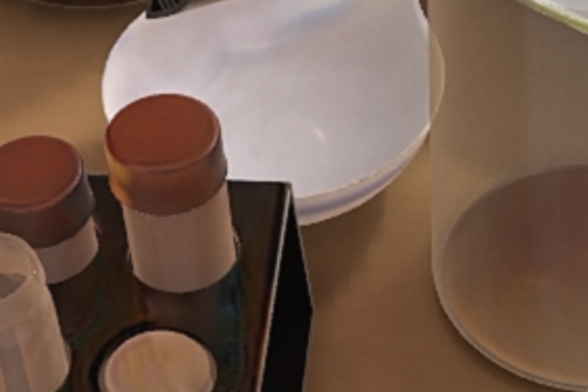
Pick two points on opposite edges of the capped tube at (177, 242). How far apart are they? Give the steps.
Actual size ≈ 2.8 cm
Opposite edges: (131, 251), (233, 232)
Apparent size = √((233 − 131)² + (251 − 232)²) = 104 px
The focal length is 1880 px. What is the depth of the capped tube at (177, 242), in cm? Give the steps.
Distance from the camera = focal length × actual size / apparent size = 1880 × 2.8 / 104 = 50.6 cm
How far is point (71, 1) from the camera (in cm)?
72.2
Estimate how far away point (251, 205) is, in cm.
53.2
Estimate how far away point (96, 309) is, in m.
0.511
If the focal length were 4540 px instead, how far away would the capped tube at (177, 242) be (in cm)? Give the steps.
Distance from the camera = focal length × actual size / apparent size = 4540 × 2.8 / 104 = 122.2 cm
